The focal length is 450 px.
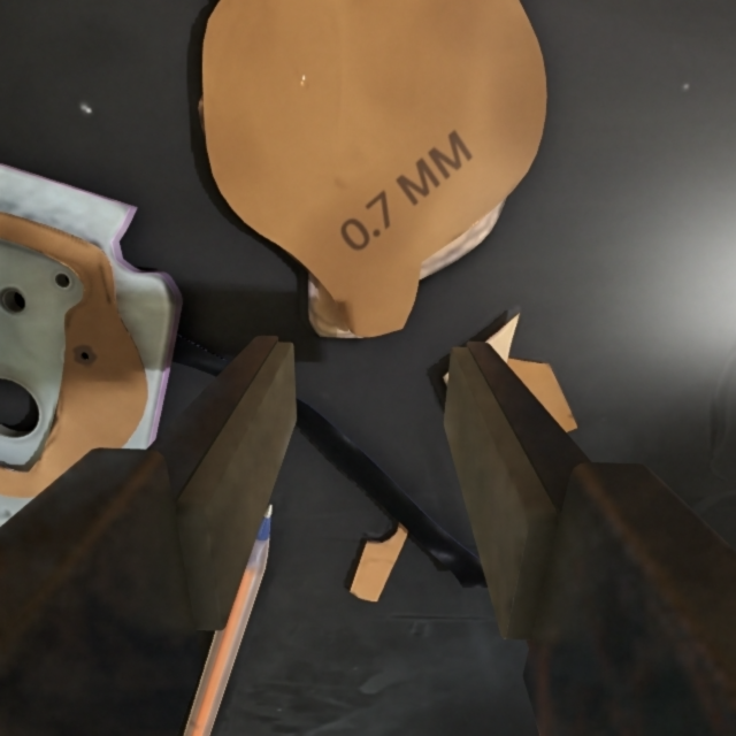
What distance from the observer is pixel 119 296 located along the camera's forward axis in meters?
0.108

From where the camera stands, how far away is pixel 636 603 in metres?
0.030

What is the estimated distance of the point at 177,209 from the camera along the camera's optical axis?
4.27 inches

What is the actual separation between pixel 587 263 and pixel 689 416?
5.6cm

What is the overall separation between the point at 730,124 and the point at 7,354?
0.184 metres

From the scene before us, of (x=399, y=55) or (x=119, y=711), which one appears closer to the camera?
(x=119, y=711)

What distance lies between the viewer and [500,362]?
0.253 feet

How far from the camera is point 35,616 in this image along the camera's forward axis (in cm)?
2.5

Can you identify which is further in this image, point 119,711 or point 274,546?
point 274,546

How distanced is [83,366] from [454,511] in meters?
0.110

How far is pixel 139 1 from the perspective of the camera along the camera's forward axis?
0.313 feet

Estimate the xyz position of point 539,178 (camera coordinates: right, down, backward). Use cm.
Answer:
(4.1, -4.5, -10.8)

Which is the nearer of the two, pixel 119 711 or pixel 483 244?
pixel 119 711

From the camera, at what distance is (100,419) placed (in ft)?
0.382

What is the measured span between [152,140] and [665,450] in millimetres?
160

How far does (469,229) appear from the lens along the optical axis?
10.8 centimetres

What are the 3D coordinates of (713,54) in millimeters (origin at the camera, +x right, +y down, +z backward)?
(77, -70, -100)
